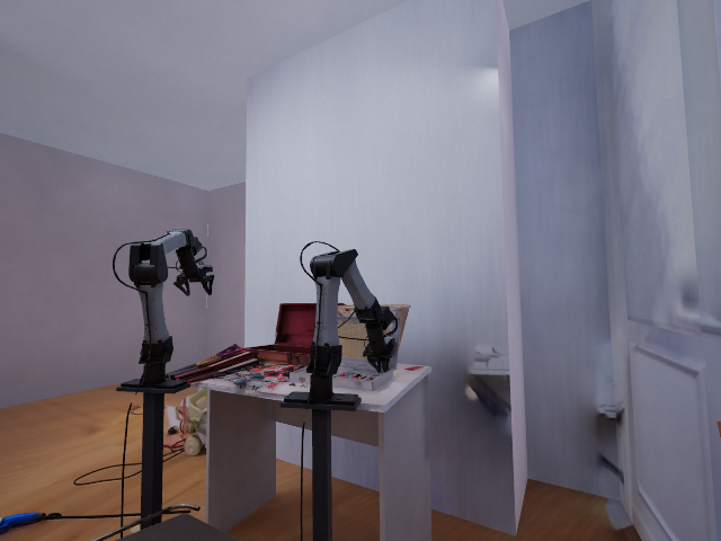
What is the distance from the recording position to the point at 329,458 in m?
0.939

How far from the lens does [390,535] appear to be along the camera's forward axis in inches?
41.90

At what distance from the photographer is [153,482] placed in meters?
1.091

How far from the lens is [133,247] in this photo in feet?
3.562

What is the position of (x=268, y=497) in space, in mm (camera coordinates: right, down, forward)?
(-470, 1162, 1752)

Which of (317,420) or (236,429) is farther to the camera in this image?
(236,429)

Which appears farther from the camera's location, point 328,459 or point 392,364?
point 392,364

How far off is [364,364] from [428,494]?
58.2 cm

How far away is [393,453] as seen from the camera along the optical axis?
3.637 feet

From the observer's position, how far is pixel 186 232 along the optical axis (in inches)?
51.01

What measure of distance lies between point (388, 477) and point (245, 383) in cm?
54.9

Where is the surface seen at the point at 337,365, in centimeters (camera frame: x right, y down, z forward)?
(-6.4, 26.4, 95.1)

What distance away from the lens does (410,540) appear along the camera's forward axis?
119.1 centimetres

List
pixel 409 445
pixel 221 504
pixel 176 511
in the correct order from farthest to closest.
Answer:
pixel 176 511 > pixel 221 504 > pixel 409 445

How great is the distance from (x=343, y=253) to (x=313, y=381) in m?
0.365

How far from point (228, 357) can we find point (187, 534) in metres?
0.619

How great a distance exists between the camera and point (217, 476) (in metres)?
1.509
